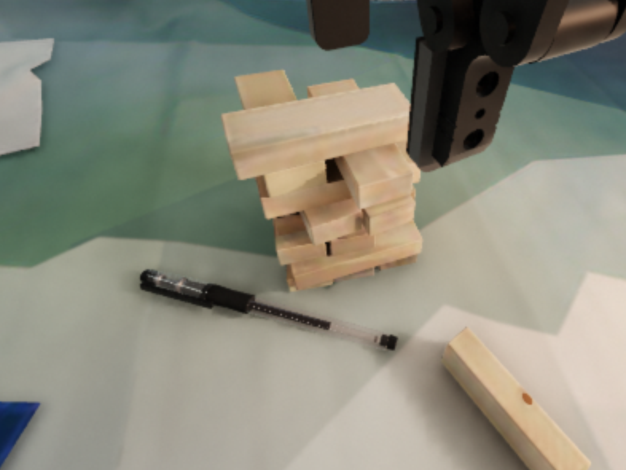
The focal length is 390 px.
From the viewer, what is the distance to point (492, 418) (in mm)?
183

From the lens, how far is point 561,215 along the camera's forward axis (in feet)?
0.83

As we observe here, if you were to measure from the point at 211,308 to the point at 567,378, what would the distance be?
0.20m

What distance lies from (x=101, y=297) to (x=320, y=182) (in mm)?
158

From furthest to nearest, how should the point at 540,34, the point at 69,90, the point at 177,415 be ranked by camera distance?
the point at 69,90 > the point at 177,415 > the point at 540,34

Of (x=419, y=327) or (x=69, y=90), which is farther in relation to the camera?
(x=69, y=90)

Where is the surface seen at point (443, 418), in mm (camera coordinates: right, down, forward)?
(68, 90, 195)

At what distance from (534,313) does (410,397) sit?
9.0cm

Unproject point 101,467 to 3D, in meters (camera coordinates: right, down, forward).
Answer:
(-0.082, 0.097, 0.214)

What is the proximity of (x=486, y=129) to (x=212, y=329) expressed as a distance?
196 mm

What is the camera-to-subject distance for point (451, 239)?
254 millimetres

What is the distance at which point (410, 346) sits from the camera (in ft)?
0.72

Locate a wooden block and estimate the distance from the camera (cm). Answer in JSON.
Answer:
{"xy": [496, 383], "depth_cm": 17.5}

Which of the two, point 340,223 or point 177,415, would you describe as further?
point 177,415

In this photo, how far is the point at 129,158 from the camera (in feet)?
1.10

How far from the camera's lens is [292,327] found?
0.24m

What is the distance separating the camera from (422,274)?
24.2 cm

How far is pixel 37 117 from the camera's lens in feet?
1.22
